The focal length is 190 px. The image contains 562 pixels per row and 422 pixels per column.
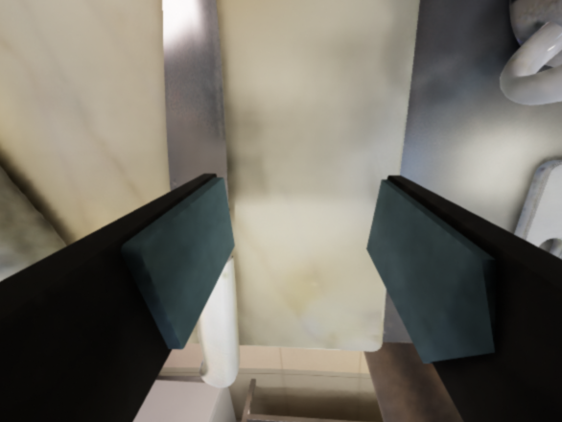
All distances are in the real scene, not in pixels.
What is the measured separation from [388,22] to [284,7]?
0.05 m

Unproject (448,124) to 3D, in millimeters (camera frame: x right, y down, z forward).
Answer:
(107, -55, 115)

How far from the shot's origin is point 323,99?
104 mm

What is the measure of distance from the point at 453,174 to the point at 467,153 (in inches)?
0.57

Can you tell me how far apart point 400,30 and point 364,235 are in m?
0.11

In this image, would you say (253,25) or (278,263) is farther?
(278,263)

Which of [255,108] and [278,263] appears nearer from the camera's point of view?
[255,108]

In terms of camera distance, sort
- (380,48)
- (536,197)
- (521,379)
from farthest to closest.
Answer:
(536,197) > (380,48) > (521,379)

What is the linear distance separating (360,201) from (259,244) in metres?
0.07

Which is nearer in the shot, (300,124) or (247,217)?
(300,124)

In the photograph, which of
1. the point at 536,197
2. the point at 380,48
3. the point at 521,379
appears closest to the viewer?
the point at 521,379

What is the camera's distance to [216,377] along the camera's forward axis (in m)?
0.16

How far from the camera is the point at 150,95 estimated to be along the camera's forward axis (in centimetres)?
11.6

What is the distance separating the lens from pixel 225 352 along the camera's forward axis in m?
0.15

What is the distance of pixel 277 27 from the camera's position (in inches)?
3.81

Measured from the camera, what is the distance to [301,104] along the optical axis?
106 mm

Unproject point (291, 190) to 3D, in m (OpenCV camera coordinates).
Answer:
(0.007, -0.013, 0.123)

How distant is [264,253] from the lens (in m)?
0.14

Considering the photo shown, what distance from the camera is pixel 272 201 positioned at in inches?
5.01

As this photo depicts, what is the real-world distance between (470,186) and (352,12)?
0.426 ft

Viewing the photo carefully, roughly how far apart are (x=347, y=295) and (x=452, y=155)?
0.12 metres

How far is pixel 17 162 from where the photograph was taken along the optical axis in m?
0.14

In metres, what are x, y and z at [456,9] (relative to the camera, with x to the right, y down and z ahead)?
(0.097, -0.111, 0.098)
